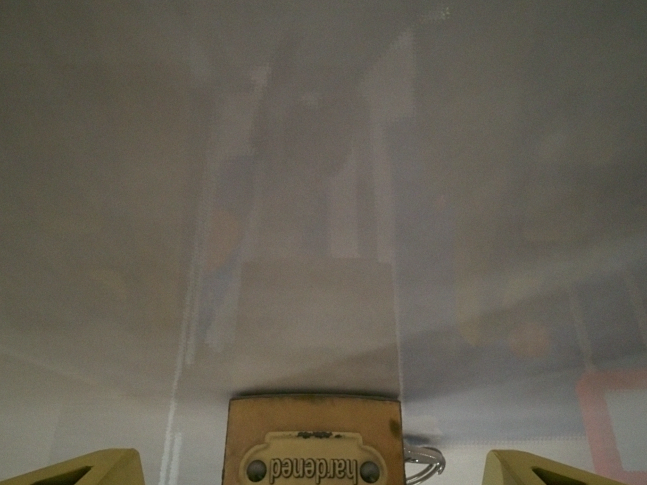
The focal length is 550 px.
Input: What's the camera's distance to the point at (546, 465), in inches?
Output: ~3.2 in
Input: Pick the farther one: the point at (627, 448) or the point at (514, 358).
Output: The point at (627, 448)
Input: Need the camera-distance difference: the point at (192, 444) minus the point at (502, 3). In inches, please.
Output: ~4.1 in
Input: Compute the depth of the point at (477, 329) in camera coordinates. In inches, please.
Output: ~2.7 in
